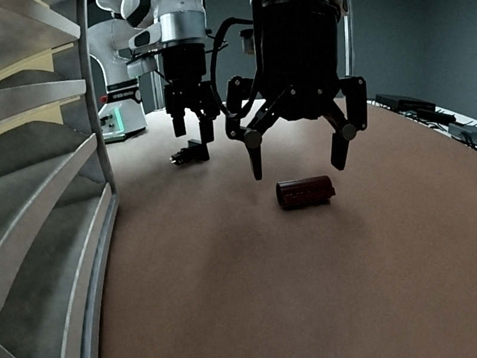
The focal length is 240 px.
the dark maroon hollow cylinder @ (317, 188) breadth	27 mm.
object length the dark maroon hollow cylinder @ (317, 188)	66 mm.
